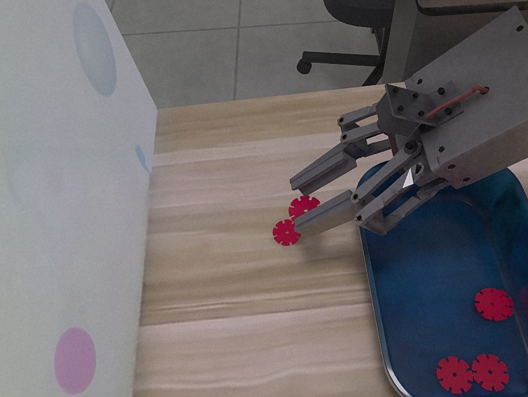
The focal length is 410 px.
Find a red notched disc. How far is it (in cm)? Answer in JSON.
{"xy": [454, 383], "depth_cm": 37.2}
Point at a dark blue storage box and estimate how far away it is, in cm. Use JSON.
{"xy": [485, 245], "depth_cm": 43.7}
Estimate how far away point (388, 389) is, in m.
0.38
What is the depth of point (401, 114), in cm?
25.9
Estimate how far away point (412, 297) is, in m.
0.41
